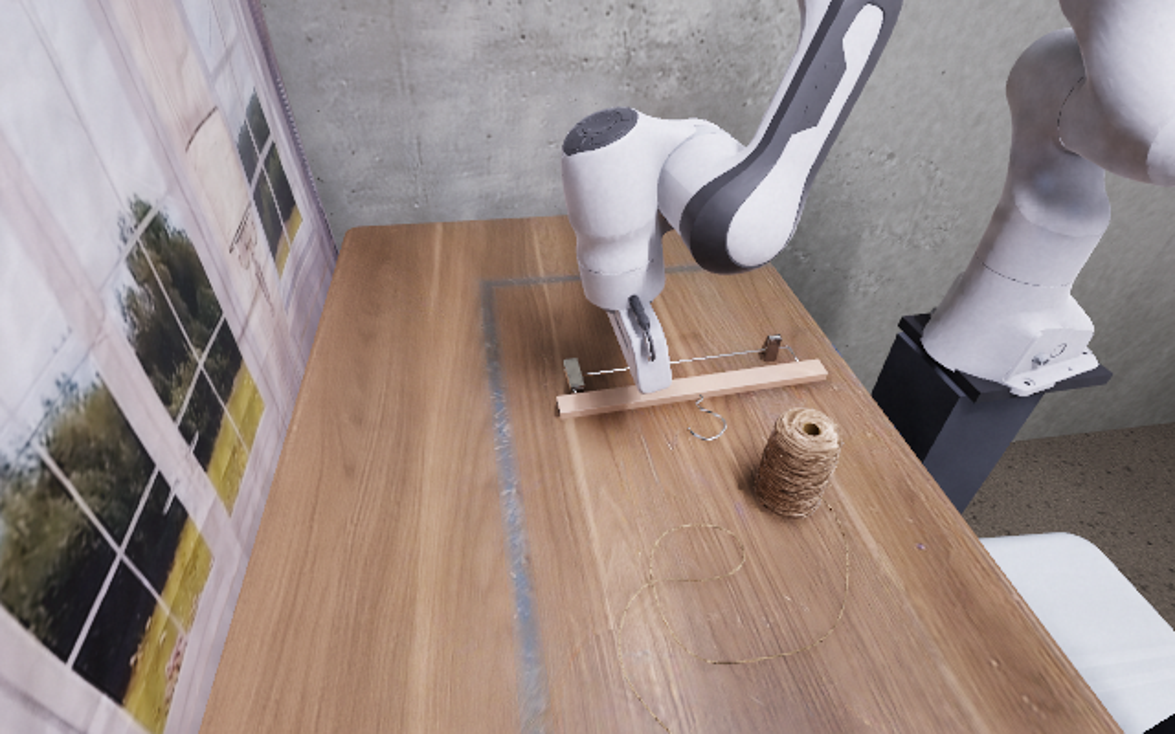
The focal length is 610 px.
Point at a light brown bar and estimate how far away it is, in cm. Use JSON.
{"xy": [781, 377], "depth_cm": 78.5}
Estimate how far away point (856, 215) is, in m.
1.277
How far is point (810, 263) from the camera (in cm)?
133.8
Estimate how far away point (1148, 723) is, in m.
0.948
